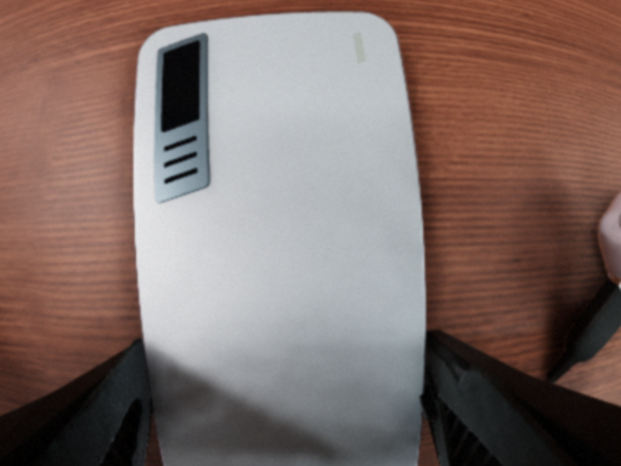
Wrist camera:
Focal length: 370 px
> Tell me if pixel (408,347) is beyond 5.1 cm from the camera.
Yes
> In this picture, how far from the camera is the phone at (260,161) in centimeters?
8.5 cm
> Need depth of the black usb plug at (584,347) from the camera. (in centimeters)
9.4 cm
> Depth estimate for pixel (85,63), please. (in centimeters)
9.3 cm
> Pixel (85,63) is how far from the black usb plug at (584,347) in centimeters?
18.6 cm
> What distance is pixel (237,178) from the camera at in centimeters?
8.5 cm
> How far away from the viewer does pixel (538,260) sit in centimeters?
10.4 cm
